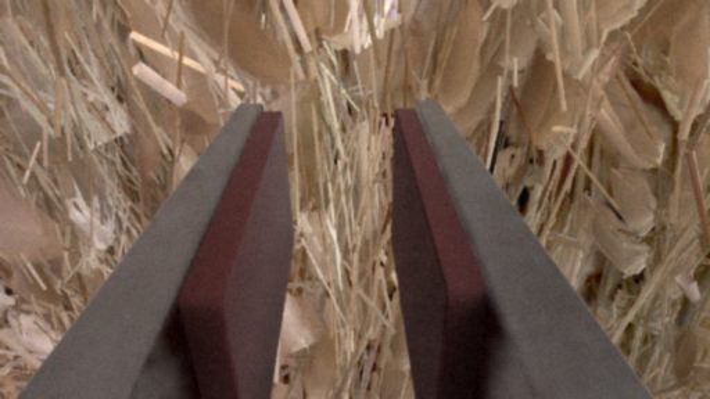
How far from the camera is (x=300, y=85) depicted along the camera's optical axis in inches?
5.03

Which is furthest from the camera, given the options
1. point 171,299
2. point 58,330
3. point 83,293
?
point 58,330

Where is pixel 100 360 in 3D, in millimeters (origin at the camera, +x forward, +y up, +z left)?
(29, -10, 15)

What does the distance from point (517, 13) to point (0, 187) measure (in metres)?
0.13

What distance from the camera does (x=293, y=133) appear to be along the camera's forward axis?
11.9 cm

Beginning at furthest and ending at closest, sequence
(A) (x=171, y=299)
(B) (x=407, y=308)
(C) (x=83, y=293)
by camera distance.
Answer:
(C) (x=83, y=293) → (B) (x=407, y=308) → (A) (x=171, y=299)

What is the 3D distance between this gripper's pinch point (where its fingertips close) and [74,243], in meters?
0.12

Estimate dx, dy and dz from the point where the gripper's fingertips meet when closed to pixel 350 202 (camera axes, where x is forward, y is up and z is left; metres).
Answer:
(0.067, -0.004, -0.001)

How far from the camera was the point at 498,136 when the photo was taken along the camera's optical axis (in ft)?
0.46

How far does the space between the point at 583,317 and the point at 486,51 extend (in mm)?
129

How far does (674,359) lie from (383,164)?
150mm

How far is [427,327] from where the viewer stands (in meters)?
0.04

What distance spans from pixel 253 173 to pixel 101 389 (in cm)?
2.9

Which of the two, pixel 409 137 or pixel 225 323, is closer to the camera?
pixel 225 323

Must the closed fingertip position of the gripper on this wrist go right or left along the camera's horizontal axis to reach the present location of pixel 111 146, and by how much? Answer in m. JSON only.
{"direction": "left", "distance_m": 0.074}

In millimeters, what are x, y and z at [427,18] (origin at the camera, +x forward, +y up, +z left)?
(144, 54, -22)

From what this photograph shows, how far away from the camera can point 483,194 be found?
4.6cm

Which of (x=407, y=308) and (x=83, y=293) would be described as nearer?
(x=407, y=308)

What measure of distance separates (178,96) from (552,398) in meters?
0.05

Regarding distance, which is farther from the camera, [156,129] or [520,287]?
[156,129]

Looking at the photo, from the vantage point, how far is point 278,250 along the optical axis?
0.06 meters

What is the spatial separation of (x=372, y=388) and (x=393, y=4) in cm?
13.6

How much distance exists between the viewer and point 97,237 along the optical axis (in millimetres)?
158

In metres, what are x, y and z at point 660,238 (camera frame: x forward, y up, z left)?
(0.176, -0.014, -0.111)

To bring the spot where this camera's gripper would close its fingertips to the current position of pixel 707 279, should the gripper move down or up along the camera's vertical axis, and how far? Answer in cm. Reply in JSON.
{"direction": "down", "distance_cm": 3.6}

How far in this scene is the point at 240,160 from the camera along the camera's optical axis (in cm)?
5.5

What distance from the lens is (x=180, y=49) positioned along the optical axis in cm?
9.1
